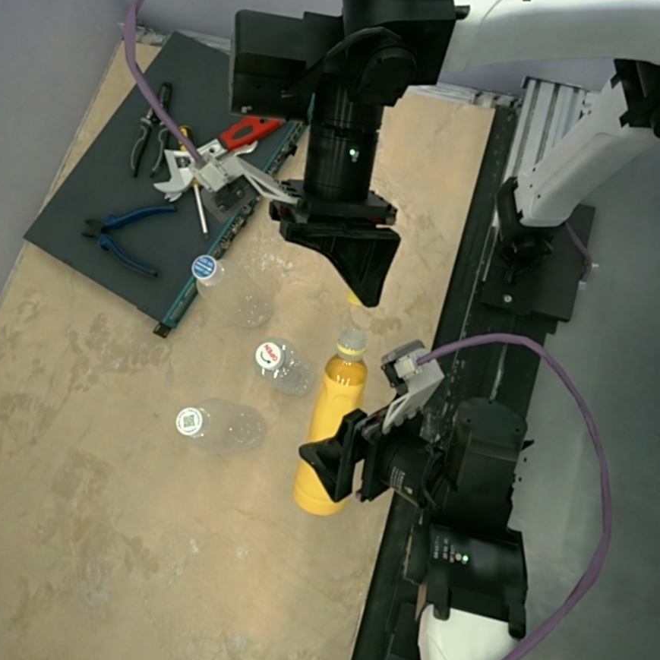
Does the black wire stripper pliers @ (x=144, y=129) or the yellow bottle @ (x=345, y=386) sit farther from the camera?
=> black wire stripper pliers
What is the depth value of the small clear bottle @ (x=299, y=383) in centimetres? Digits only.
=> 69.1
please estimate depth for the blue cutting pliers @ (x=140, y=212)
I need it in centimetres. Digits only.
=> 79.7
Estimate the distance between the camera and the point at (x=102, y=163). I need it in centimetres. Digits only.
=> 84.4
